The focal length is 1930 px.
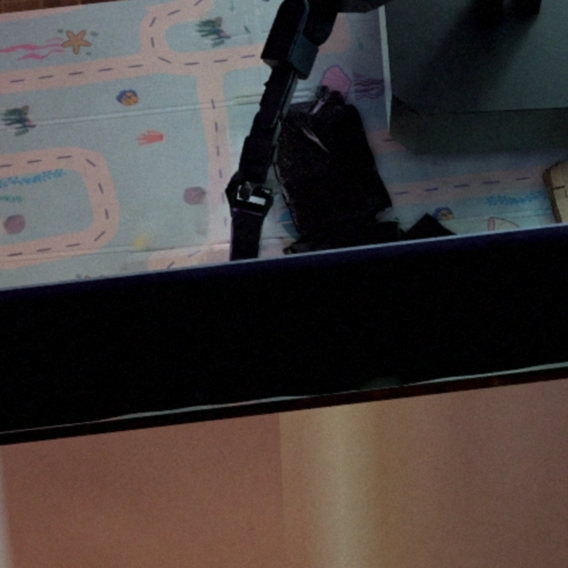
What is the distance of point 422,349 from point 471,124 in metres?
0.597

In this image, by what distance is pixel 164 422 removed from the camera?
180.84 inches

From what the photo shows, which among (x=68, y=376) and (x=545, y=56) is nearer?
(x=68, y=376)

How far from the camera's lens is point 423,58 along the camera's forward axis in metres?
4.693

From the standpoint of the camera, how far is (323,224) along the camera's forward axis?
474.6cm

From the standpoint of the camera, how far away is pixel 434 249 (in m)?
3.947

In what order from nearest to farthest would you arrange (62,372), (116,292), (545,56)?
(116,292)
(62,372)
(545,56)

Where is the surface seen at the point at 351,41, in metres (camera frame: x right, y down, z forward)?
(0.175, -0.627, 4.997)

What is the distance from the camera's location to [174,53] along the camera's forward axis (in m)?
4.990

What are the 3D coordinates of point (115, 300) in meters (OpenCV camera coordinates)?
(-0.349, 0.035, 3.999)

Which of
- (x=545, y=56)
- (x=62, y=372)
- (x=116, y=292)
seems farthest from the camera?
(x=545, y=56)

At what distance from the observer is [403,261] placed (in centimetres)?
398.9

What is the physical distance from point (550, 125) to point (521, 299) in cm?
59.9

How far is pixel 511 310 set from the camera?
434.7cm

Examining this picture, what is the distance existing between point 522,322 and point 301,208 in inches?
26.23

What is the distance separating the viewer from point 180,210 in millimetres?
4811

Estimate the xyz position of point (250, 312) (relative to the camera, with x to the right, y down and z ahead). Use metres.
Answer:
(-0.071, 0.061, 4.164)

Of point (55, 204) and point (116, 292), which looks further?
point (55, 204)

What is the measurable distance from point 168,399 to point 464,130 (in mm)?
976

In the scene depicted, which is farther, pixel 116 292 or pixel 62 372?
pixel 62 372

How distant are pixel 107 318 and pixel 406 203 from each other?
102.9 centimetres

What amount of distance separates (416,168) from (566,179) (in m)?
0.372

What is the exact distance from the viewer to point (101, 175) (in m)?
4.853
